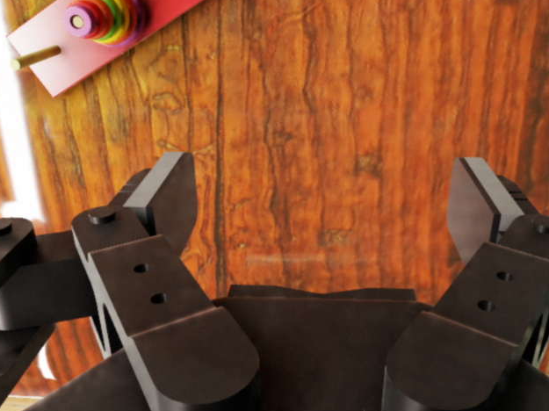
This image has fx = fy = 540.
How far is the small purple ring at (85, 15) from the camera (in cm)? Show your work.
True size ≈ 2.2 cm
Opposite edges: (62, 21), (96, 21)
Size in pixels = 96 - 62 = 34 px
Distance from the camera = focal length * true size / size in pixels = 540 * 2.2 / 34 = 34.9 cm
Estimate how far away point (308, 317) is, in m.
0.08
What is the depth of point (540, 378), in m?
0.07
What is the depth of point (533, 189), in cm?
47.4
